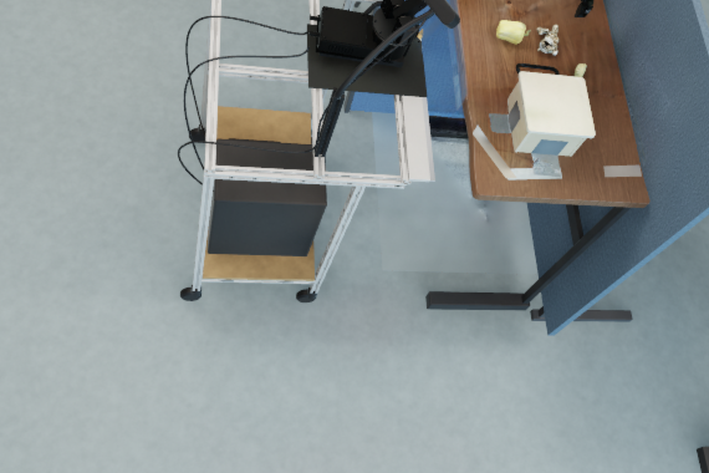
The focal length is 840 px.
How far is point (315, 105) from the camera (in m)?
1.724
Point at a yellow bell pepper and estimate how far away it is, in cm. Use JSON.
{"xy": [515, 29], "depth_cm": 191.5}
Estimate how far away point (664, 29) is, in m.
1.825
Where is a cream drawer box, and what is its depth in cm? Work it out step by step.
Location: (550, 118)
Opposite edges: (549, 140), (555, 74)
Size in pixels = √((555 − 549)² + (140 − 74)²) = 66 px
Physical size ≈ 14.8 cm
Depth = focal length × physical size / size in pixels = 840 × 14.8 / 66 = 188.4 cm
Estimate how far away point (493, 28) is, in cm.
196.0
